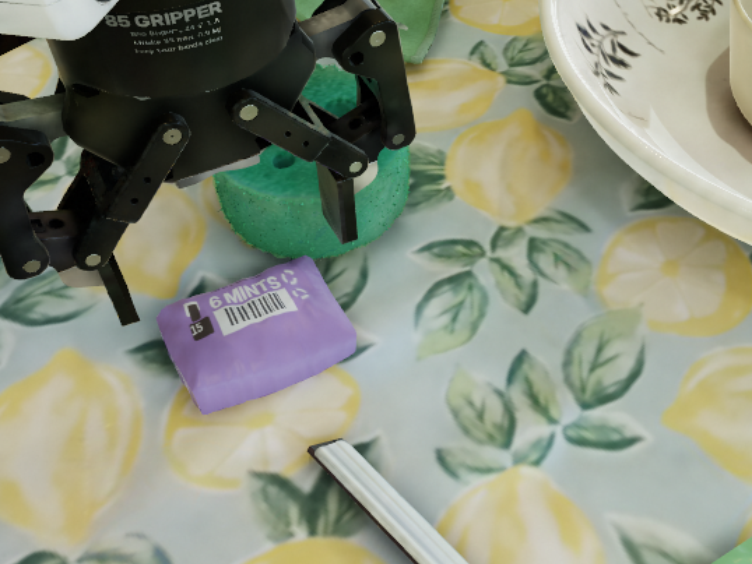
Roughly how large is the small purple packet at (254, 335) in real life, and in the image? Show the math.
Real size ~ 7.4 cm
Opposite edges: (174, 364), (339, 306)
Size in the image = sqrt((339 - 174)**2 + (364 - 306)**2) = 175 px
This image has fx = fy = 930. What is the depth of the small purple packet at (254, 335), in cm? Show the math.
Distance from the camera = focal length * real size / size in the image = 930 * 7.4 / 175 = 39.3 cm
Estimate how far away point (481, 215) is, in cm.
46.2
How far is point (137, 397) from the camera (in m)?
0.39
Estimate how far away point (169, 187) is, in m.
0.47
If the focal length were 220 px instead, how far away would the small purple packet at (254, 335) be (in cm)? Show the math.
Distance from the camera = focal length * real size / size in the image = 220 * 7.4 / 175 = 9.3 cm
